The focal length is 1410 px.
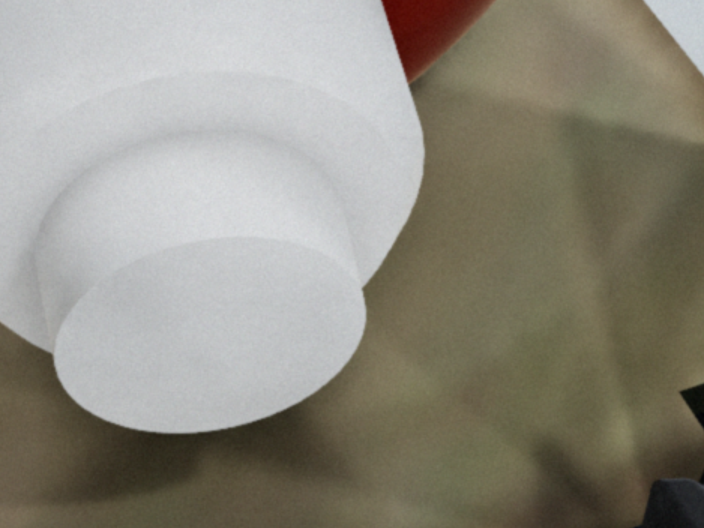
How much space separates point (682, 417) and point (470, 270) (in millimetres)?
28

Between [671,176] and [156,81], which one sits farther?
[671,176]

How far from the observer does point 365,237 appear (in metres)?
0.126

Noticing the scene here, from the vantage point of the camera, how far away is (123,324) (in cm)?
10.9

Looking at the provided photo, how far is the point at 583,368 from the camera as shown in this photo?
0.153 meters

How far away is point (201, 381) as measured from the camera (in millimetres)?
117

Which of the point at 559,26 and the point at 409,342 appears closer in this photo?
the point at 409,342

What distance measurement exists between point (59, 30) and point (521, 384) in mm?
68

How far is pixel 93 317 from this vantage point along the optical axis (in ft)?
0.354

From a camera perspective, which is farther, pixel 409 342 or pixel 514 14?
pixel 514 14

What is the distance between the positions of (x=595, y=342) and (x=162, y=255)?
6.5 cm

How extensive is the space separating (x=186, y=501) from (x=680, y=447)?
0.051 meters

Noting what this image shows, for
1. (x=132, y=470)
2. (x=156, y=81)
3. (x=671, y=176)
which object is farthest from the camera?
(x=671, y=176)

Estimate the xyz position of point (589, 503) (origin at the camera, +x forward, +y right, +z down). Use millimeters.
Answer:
(143, 24, 24)

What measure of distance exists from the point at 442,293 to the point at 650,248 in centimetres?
2.5

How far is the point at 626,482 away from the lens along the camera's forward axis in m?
0.144

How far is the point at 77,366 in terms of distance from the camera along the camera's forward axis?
0.113 metres

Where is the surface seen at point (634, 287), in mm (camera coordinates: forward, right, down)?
(160, 31, 3)

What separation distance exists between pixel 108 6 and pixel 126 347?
0.088 ft

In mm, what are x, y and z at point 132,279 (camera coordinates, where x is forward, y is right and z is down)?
(105, -17, 1)

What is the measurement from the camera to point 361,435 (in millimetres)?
146

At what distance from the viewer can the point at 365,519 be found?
0.140 m

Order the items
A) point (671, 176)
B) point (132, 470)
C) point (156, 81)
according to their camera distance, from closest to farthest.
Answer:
point (156, 81), point (132, 470), point (671, 176)
